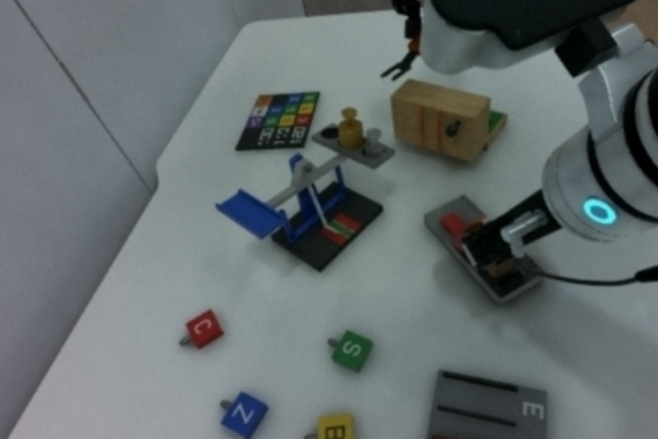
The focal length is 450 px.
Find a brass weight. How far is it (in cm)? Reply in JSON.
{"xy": [345, 130], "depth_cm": 43.1}
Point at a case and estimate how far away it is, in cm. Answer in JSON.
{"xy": [422, 106], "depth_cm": 46.2}
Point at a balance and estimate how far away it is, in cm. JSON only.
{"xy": [327, 224], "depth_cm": 44.3}
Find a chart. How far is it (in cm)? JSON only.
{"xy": [275, 128], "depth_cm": 58.3}
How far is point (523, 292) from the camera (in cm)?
38.0
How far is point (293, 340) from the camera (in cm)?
37.9
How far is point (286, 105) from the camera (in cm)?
61.8
